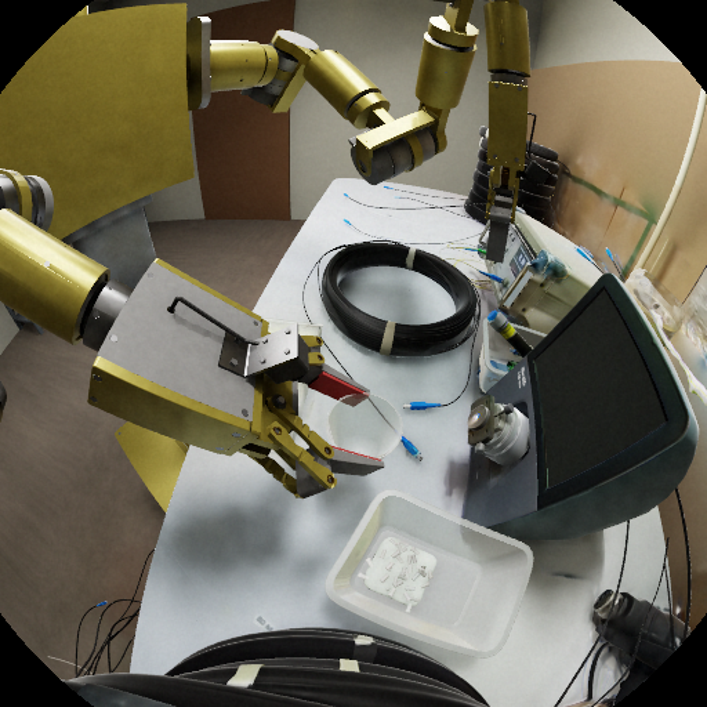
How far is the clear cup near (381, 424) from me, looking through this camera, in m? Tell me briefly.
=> The clear cup near (381, 424) appears at a camera distance of 0.285 metres.
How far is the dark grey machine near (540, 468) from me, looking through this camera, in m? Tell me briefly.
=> The dark grey machine near (540, 468) appears at a camera distance of 0.228 metres.
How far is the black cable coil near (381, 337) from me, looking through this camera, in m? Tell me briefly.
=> The black cable coil near (381, 337) appears at a camera distance of 0.460 metres.
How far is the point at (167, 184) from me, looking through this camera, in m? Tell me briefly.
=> The point at (167, 184) appears at a camera distance of 0.335 metres.
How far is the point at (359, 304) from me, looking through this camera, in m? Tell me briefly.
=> The point at (359, 304) appears at a camera distance of 0.567 metres.
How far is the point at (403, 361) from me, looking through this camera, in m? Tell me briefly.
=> The point at (403, 361) appears at a camera distance of 0.477 metres.
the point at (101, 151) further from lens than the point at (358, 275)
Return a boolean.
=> False
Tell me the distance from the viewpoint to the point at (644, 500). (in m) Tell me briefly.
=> The estimated depth of the point at (644, 500) from the camera is 0.160 metres.
